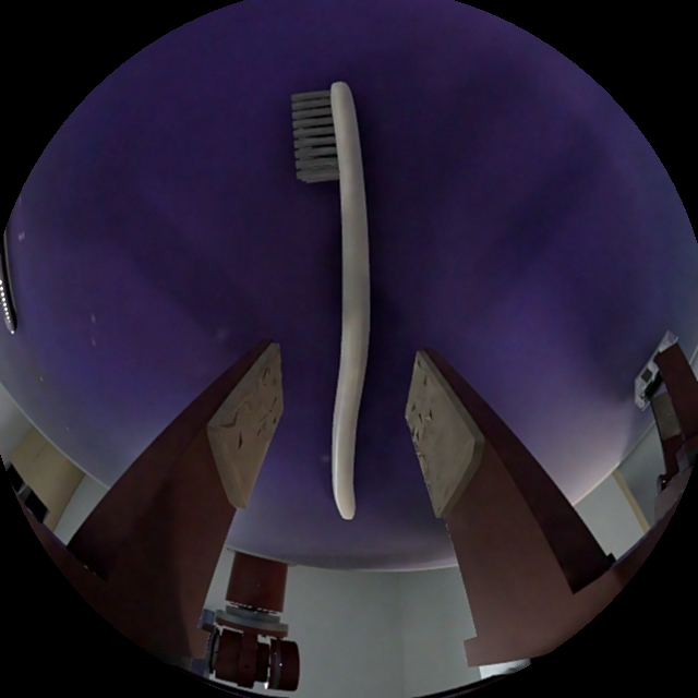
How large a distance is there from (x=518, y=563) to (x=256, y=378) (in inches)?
2.17

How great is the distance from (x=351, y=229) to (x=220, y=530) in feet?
0.219

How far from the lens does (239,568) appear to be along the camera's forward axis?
27.2 centimetres

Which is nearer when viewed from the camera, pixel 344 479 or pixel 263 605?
pixel 344 479

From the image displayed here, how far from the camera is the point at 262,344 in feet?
0.211

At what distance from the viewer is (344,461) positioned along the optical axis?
3.57 inches

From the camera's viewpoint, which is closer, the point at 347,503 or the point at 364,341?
the point at 364,341

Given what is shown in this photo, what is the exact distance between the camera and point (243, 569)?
0.885ft

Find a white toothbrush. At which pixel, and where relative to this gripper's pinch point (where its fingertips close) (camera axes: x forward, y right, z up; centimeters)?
(338, 142), offset (-3.1, -0.2, 5.5)

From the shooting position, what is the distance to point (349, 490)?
10.5cm

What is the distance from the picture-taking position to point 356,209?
50 millimetres

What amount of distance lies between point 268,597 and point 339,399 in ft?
1.395

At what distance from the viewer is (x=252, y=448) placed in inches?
1.83

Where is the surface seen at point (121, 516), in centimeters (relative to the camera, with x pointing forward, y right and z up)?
(1.4, -2.4, -1.8)

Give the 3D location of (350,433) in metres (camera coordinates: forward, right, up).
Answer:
(0.083, 0.001, -0.029)

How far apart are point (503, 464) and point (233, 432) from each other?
0.137ft

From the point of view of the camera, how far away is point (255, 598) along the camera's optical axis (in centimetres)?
22.9

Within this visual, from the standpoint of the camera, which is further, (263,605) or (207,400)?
(263,605)
